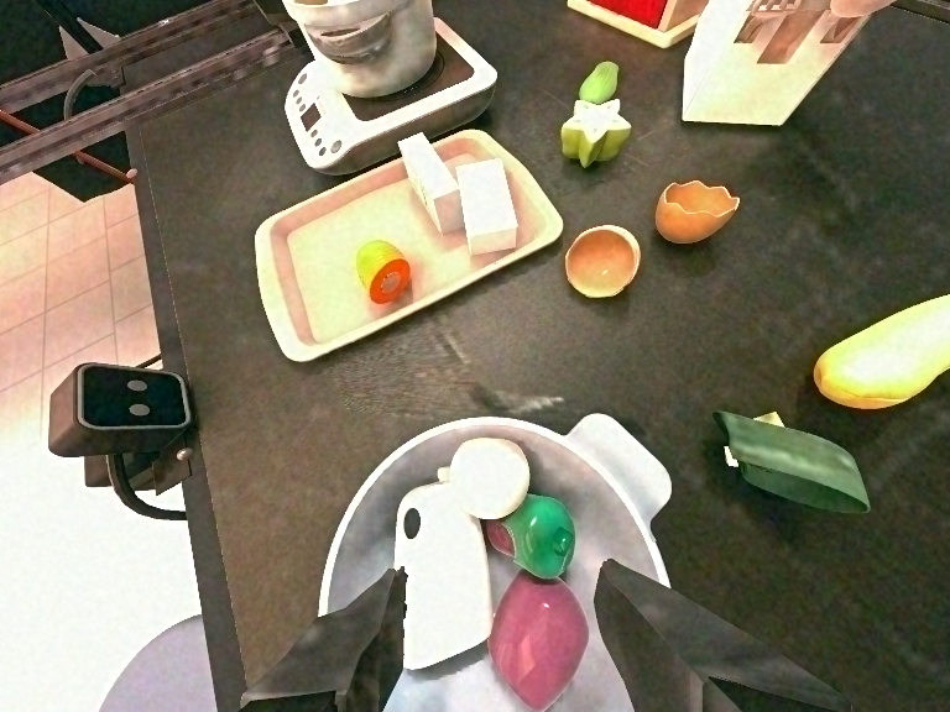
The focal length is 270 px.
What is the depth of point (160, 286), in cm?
23.8
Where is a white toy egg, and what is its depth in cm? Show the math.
Pixel: (487, 477)
Edge pixels: (450, 478), (529, 478)
Apparent size = 529 - 450 = 79 px
Real size: about 3.5 cm
Distance from the camera = focal length * real size / apparent size = 270 * 3.5 / 79 = 12.0 cm
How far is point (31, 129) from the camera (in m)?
0.369
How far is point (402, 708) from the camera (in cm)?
10.3
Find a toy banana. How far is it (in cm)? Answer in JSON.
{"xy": [897, 364], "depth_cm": 12.0}
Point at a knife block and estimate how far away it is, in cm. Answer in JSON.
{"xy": [711, 93], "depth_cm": 21.6}
